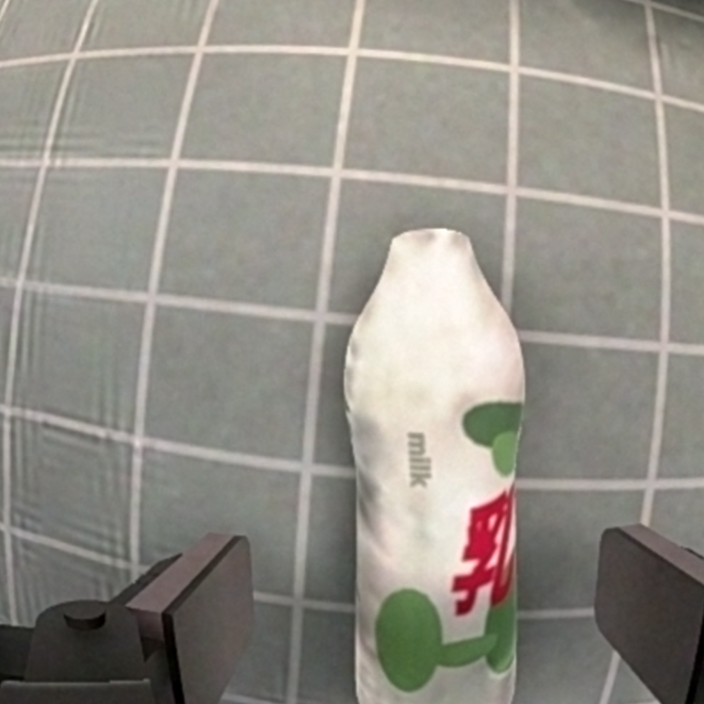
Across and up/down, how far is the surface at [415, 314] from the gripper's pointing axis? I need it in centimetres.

left by 0.2, then up by 5.1

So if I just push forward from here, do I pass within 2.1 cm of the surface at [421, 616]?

Yep

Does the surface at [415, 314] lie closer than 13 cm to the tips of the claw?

Yep

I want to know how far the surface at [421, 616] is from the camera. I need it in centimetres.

9.2

